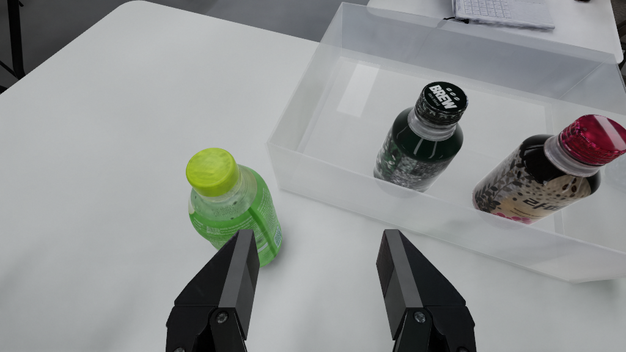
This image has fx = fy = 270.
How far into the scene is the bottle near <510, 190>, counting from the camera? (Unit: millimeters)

255 millimeters

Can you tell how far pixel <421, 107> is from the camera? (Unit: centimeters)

22.2 centimeters

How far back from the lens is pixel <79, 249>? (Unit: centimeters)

29.4 centimeters

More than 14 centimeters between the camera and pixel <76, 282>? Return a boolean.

True

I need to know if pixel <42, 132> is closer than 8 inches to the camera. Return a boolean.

False

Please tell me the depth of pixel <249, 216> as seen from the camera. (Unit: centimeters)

19.0 centimeters

